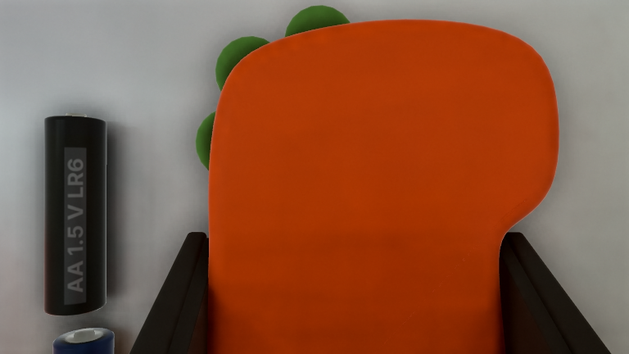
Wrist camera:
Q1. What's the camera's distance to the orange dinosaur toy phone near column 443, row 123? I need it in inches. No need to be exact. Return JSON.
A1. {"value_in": 3}

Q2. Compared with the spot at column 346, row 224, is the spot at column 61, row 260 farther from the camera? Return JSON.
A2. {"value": true}

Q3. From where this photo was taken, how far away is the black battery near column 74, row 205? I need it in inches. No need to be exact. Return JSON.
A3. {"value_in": 4}

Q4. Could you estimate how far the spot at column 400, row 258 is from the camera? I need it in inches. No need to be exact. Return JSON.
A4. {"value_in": 3}

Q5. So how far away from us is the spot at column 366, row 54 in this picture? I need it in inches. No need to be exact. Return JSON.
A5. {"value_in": 3}

